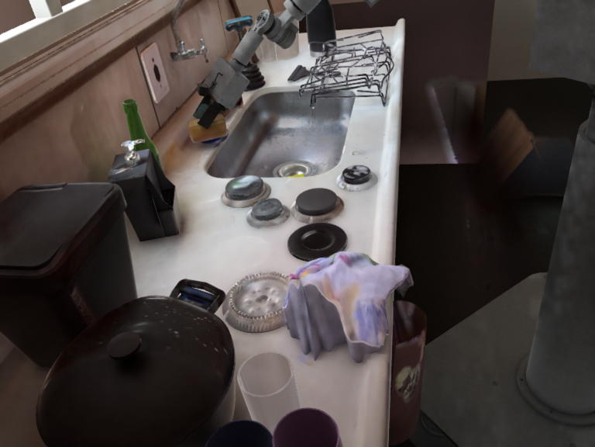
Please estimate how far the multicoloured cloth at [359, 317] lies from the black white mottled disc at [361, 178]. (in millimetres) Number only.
437
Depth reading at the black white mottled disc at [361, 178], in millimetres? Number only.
1059
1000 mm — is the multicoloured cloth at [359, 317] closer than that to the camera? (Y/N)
Y
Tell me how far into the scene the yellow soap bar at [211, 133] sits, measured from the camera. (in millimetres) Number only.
1290
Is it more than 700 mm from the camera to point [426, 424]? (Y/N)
Y
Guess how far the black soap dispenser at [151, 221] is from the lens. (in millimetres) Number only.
972
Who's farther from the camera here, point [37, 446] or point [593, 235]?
point [593, 235]
